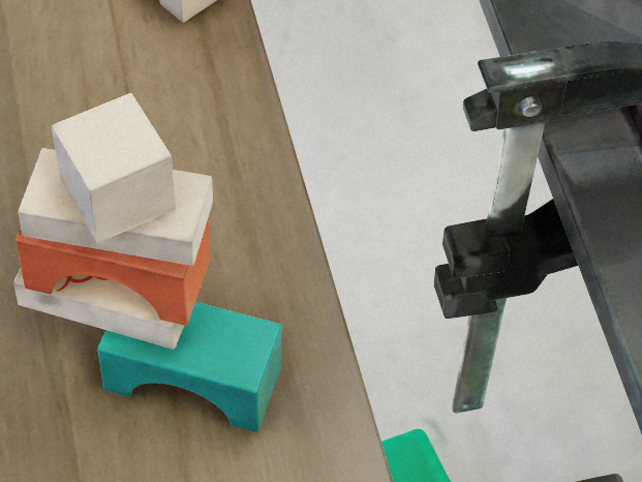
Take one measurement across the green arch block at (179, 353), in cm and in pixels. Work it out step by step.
Real size ≈ 6.4 cm
Opposite edges: (104, 332), (276, 380)
Size in pixels = √((276 - 104)² + (380 - 332)²) = 179 px
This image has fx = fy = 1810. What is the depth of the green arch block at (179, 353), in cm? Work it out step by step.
Depth = focal length × real size / size in pixels = 1810 × 6.4 / 179 = 64.7 cm
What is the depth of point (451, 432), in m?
1.434
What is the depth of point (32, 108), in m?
0.748
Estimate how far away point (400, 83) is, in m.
1.668
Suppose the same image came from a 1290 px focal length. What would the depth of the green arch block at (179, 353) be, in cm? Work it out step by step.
Depth = focal length × real size / size in pixels = 1290 × 6.4 / 179 = 46.1 cm
